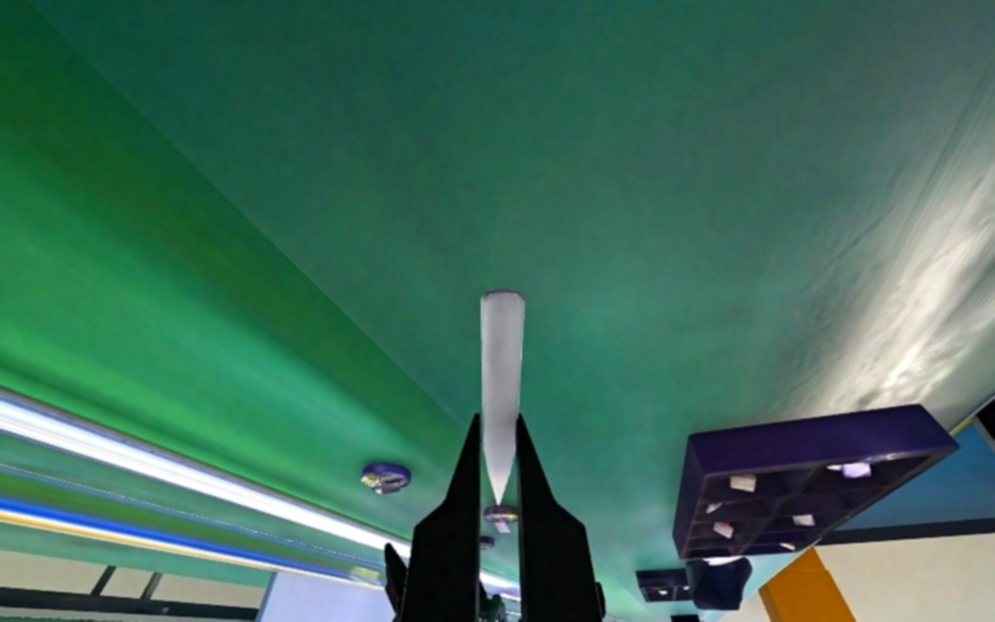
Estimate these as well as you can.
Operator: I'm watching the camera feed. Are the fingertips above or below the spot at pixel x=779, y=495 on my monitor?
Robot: Above.
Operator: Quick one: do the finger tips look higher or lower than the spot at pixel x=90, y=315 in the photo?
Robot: Lower.
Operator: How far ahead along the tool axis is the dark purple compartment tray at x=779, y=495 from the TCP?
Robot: 2.6 in.
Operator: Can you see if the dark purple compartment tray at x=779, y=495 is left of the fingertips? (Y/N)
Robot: N.
